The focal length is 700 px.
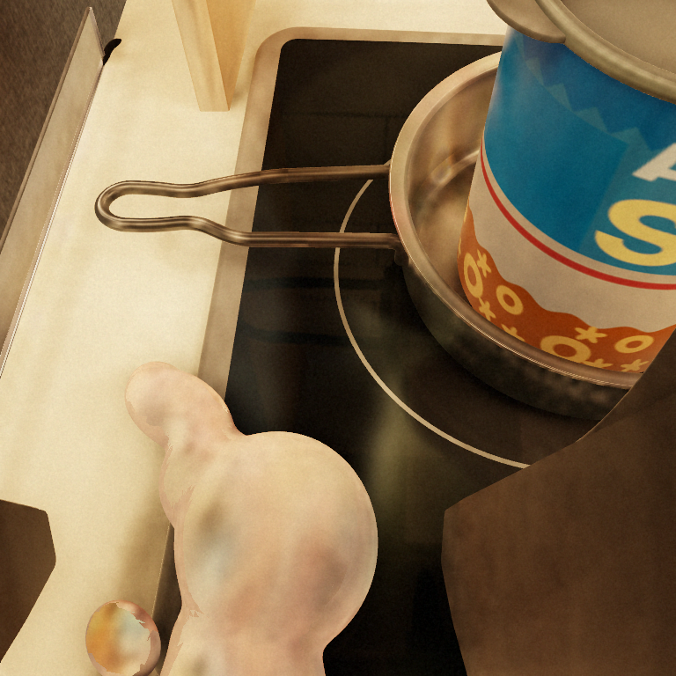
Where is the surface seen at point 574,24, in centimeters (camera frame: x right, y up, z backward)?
(3.3, 4.4, -9.9)

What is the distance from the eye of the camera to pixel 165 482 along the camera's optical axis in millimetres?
133

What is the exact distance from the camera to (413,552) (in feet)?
0.470

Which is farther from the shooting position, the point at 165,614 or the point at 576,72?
the point at 165,614

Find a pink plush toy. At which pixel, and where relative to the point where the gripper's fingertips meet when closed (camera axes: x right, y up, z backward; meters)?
(269,599), offset (0.005, -0.008, 0.011)

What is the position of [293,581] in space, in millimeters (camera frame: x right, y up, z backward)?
(-7, -39, -114)

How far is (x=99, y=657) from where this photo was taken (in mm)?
121

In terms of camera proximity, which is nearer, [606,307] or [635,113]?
[635,113]

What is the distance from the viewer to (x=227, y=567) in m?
0.115

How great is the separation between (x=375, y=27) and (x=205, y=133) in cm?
7.0

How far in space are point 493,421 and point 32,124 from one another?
0.399 m

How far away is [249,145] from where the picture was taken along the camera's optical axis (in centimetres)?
19.9

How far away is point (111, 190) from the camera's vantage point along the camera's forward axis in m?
0.163

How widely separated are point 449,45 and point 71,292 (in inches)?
5.38

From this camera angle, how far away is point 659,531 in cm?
4.7

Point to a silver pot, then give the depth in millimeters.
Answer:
[423,217], 185 millimeters

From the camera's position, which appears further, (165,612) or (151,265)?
(151,265)

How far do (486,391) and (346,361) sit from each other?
3.3cm

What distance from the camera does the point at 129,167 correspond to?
0.202 m
